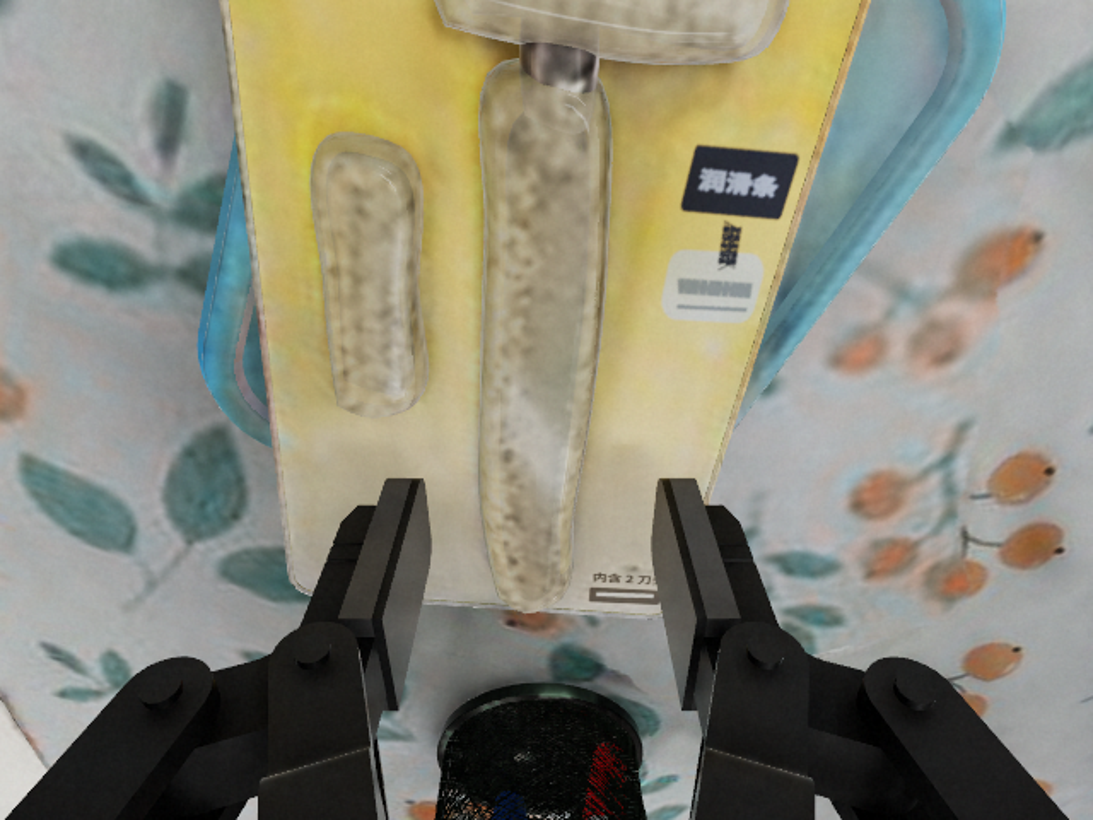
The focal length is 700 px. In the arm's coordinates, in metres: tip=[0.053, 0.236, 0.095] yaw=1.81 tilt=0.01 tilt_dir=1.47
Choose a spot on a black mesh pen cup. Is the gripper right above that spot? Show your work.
Black mesh pen cup: at (559, 738)
Going straight down, the gripper lands at: (541, 502)
Error right in the picture ≈ 0.006 m
Error up in the picture ≈ -0.145 m
Picture right, in the arm's axes = (cos(yaw), sin(yaw)) = (cos(1.81), sin(1.81)) = (-0.237, 0.972)
Picture up, in the arm's axes = (-sin(yaw), cos(yaw)) = (-0.972, -0.237)
Move = error right · picture right + error up · picture up = 0.006 · (-0.237, 0.972) + (-0.145) · (-0.972, -0.237) = (0.140, 0.040) m
Target = tip + move = (0.053, 0.236) + (0.140, 0.040) = (0.193, 0.276) m
Length of the move = √(0.140² + 0.040²) = 0.146 m
Lined up (within 0.02 m)? 0.146 ≥ 0.02, so no
